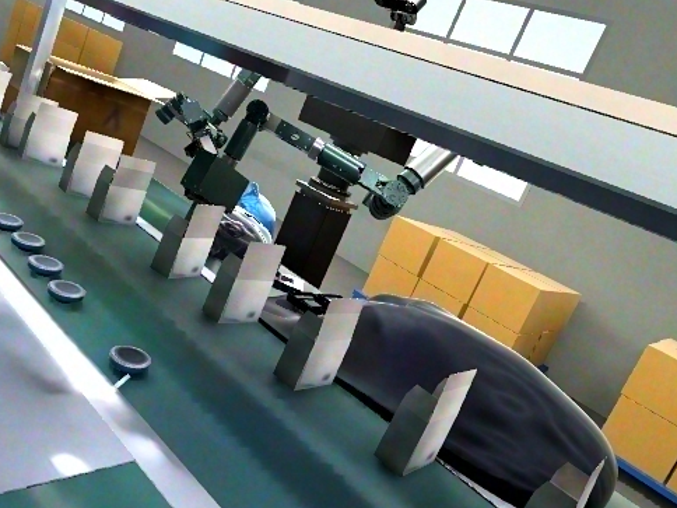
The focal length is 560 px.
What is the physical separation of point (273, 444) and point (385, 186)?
65.5 cm

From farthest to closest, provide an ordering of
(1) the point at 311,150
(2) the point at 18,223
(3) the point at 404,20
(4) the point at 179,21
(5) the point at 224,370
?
1. (3) the point at 404,20
2. (1) the point at 311,150
3. (2) the point at 18,223
4. (5) the point at 224,370
5. (4) the point at 179,21

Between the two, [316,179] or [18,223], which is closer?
[18,223]

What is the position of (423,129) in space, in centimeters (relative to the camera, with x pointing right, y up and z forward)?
(12.9, 19.0, 86.2)

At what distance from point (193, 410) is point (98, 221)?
70.8 centimetres

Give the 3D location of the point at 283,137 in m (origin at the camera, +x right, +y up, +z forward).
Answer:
(-0.117, 0.247, 1.198)

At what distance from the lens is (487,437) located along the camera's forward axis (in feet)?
2.893

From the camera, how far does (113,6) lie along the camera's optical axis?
55.00 inches

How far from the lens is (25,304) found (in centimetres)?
79.6

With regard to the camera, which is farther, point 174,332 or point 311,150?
point 311,150

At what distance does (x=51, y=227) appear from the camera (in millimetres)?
1119

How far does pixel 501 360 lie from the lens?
1012 millimetres

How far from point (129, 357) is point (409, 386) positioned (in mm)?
465

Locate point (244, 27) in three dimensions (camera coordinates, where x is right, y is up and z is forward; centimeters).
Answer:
(-10.2, 24.6, 61.1)

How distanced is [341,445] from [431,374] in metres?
0.246

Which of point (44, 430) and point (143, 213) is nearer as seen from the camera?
point (44, 430)

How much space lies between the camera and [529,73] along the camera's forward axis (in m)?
0.424

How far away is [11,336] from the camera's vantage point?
2.318ft

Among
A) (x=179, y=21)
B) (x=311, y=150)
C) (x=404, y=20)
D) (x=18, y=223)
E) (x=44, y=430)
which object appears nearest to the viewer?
(x=44, y=430)

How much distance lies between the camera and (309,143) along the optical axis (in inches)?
47.34

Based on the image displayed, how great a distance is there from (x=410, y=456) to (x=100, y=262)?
0.667 m

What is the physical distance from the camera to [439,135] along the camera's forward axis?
845 mm

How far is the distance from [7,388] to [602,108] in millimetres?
635
